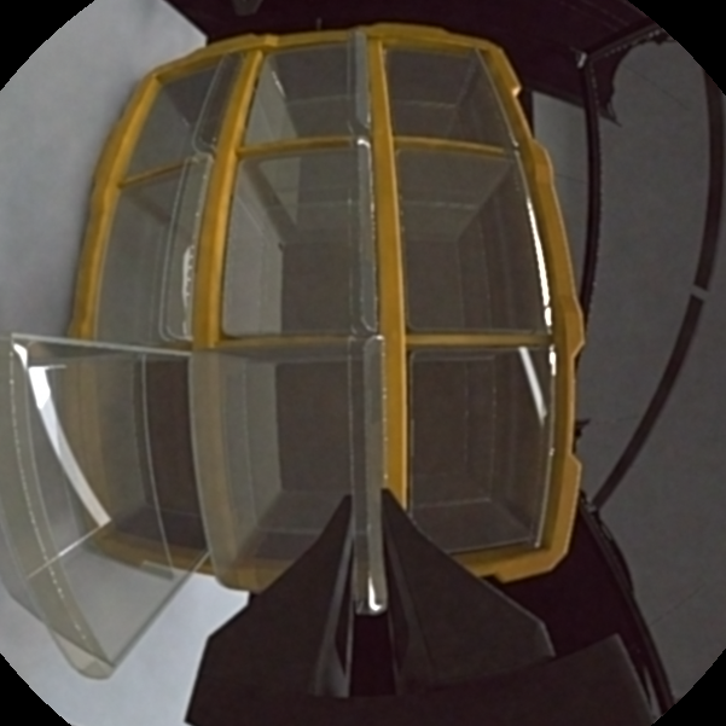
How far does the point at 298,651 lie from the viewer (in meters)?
0.03

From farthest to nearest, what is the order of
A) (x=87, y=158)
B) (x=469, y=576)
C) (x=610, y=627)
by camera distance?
(x=610, y=627) > (x=87, y=158) > (x=469, y=576)

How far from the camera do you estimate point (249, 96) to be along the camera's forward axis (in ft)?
0.51

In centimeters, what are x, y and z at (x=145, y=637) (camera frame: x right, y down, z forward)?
(-18.9, 23.6, 15.0)

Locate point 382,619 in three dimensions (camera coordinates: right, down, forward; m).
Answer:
(0.081, 1.047, 0.990)

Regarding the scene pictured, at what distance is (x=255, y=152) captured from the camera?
0.15m

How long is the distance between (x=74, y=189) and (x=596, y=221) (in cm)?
148.4

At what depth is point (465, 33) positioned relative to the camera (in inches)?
30.91

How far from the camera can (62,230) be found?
125 millimetres

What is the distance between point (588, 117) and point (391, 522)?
1566mm

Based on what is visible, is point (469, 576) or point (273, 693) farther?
point (469, 576)

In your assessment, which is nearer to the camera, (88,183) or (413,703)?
(413,703)

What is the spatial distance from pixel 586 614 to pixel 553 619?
7.26 inches

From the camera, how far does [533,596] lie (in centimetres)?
99.4

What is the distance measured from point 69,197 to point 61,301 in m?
0.07

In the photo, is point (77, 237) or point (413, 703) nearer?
point (413, 703)

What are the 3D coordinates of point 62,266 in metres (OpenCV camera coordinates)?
(-0.195, -0.065, 0.131)

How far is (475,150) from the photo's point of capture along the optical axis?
0.506 ft

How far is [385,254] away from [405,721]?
15.9cm

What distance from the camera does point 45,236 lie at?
11.1 centimetres

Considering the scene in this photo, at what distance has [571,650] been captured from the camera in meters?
0.77

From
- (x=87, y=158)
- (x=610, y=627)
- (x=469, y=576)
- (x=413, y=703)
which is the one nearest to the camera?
(x=413, y=703)

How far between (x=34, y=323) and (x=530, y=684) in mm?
246
